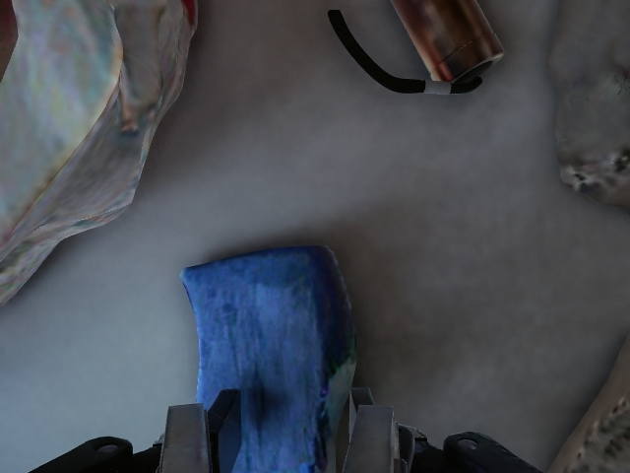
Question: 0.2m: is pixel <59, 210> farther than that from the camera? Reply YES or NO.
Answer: NO

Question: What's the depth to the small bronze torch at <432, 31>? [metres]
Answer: about 0.150m

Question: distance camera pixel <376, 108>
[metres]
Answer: about 0.174m

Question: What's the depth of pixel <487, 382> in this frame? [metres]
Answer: about 0.172m

